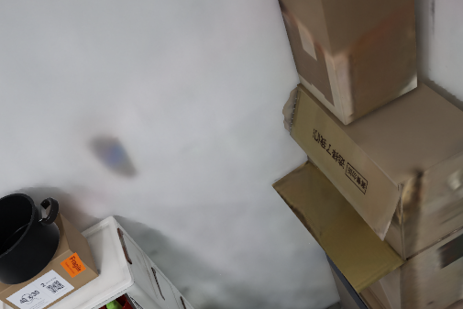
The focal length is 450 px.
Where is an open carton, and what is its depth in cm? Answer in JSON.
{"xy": [440, 171], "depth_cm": 115.2}
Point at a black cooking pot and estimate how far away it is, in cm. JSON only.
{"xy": [27, 234], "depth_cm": 123.3}
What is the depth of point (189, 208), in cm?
171.2
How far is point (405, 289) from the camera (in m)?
1.489
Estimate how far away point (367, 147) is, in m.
1.239
